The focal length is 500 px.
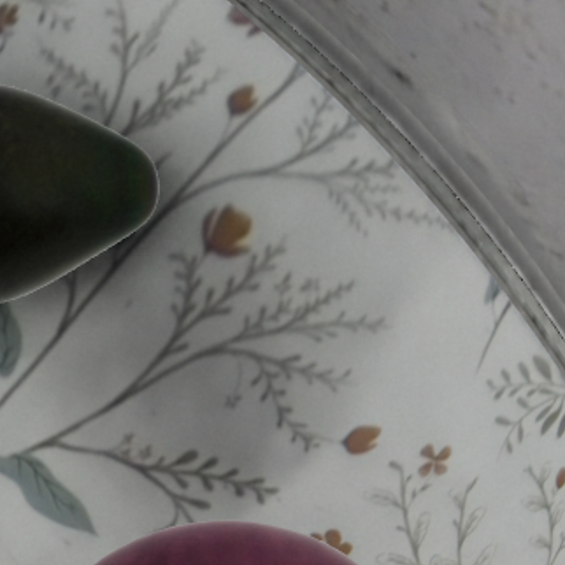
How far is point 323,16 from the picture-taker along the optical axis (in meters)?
0.224

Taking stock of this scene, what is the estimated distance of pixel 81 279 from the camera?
0.459ft

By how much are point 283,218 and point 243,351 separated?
4.1 cm

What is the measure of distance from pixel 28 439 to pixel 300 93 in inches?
5.41

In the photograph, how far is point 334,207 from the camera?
0.150m

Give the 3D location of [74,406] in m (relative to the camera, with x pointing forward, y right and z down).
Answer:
(0.137, -0.062, 0.037)

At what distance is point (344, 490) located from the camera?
0.146 m

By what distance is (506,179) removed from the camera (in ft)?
0.692

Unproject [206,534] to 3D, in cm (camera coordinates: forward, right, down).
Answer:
(7.7, -1.3, 4.3)

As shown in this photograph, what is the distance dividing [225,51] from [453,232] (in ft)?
0.303

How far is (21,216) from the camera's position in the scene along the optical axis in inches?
3.71

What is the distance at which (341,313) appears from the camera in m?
0.148

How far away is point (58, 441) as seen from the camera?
0.136m

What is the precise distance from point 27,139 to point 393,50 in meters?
0.170

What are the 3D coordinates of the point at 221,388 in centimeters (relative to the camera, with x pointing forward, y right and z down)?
(14.3, -1.8, 3.1)

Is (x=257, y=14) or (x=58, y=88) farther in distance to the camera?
(x=257, y=14)

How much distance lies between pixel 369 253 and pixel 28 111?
10.2 cm

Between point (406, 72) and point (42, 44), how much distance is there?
15.3 cm

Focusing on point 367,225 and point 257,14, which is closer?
point 367,225

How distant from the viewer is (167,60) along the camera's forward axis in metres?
0.146
